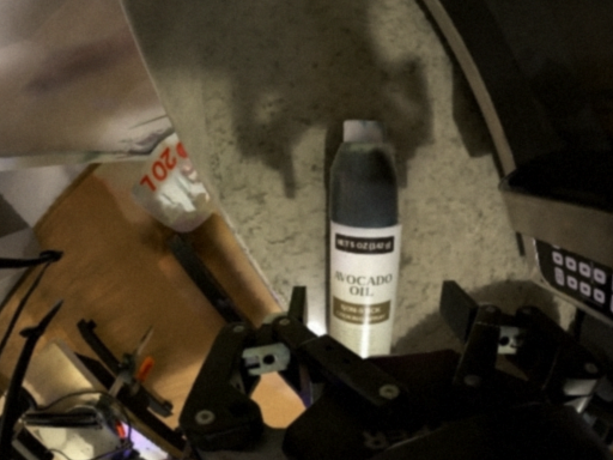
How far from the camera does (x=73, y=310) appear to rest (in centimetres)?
115.1

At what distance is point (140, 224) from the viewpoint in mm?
1075

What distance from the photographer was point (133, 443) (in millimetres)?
355

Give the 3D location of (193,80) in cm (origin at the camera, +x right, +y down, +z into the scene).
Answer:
(-9.3, -11.8, 19.8)

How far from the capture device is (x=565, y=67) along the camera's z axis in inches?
3.47

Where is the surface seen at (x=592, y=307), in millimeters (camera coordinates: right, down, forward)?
(215, 61, 137)

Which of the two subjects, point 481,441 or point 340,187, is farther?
point 340,187

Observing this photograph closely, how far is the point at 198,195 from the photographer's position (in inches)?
33.90

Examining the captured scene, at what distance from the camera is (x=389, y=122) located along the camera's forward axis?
21.3 centimetres

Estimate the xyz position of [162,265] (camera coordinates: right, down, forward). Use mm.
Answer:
(-613, 148, 1118)

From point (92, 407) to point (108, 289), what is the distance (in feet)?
3.18

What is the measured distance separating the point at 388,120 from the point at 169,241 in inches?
40.92

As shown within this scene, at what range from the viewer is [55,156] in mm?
453

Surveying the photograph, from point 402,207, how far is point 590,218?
152 mm

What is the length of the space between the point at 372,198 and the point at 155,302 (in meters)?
1.27

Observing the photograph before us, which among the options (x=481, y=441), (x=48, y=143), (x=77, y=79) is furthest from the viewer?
(x=48, y=143)

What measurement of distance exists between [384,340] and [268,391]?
4.348ft

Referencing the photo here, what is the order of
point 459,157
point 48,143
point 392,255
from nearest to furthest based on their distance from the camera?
1. point 392,255
2. point 459,157
3. point 48,143

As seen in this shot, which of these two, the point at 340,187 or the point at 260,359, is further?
the point at 340,187

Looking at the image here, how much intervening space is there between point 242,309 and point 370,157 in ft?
3.67

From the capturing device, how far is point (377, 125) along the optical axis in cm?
17.8

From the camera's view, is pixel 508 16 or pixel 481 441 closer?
pixel 481 441

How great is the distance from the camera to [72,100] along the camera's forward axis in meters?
0.35
